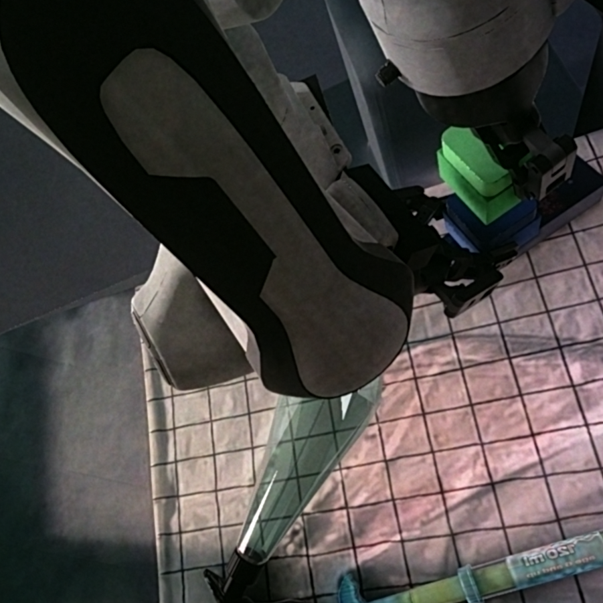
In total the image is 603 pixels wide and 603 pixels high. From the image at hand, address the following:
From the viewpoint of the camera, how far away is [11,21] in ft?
0.431

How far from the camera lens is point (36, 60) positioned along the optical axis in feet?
0.450

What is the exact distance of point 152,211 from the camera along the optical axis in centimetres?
17.6

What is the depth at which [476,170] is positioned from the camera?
0.393 m

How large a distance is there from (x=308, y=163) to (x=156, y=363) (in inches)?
13.14

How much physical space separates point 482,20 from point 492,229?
0.886 ft

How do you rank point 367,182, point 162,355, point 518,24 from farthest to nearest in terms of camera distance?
point 367,182 → point 162,355 → point 518,24

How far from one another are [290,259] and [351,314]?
0.161 feet

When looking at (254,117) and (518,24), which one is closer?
(254,117)

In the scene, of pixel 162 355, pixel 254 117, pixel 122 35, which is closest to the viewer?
pixel 122 35

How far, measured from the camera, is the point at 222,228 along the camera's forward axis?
0.190m

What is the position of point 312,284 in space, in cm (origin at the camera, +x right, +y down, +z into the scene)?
(0.5, -0.7, 22.8)

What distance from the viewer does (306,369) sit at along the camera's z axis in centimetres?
25.8

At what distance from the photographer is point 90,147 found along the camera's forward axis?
15.5 centimetres

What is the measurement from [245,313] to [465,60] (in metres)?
0.156

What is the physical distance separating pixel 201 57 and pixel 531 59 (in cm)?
19.9

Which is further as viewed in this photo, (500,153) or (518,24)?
(500,153)

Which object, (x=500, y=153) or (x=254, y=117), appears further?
(x=500, y=153)

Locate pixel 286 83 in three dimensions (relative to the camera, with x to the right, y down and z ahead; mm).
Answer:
(-18, -261, 638)

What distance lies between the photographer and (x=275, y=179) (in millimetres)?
190

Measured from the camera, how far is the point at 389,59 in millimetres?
279

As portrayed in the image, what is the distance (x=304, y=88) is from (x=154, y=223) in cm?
59.4

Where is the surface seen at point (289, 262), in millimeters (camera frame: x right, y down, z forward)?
(-5, -16, 214)
